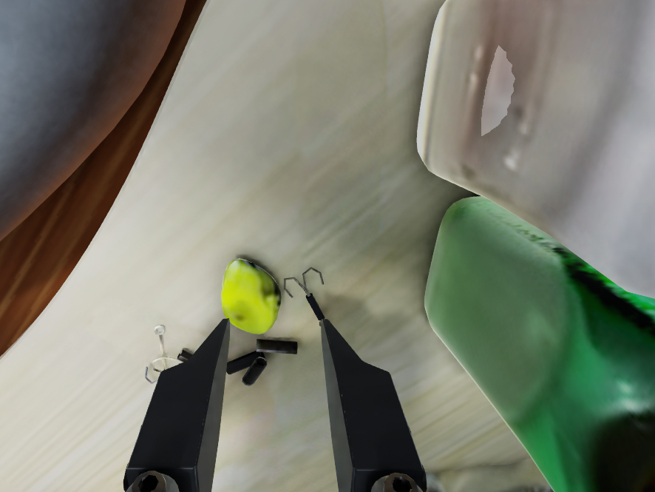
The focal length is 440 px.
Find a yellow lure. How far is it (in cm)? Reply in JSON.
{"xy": [260, 295], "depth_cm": 15.9}
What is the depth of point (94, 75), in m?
0.198
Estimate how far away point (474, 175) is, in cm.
11.1
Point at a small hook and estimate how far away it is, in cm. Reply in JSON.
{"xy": [308, 297], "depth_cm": 16.8}
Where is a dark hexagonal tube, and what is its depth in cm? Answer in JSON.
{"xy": [265, 346], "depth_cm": 17.5}
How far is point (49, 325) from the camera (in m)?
0.176
